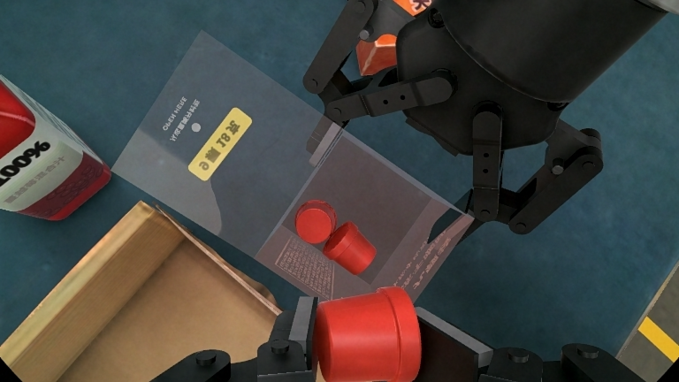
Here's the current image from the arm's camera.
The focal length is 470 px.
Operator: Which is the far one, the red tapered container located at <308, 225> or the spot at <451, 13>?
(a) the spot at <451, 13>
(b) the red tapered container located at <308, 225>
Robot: b
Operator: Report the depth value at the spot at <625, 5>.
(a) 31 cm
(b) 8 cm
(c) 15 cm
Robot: c
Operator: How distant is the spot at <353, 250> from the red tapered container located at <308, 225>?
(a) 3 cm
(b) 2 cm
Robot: a
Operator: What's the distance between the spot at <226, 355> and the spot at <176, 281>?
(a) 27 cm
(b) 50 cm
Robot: a
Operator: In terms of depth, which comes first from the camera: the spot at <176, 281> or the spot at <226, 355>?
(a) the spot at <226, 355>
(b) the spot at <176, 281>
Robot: a
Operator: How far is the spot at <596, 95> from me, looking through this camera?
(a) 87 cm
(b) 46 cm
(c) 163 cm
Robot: b
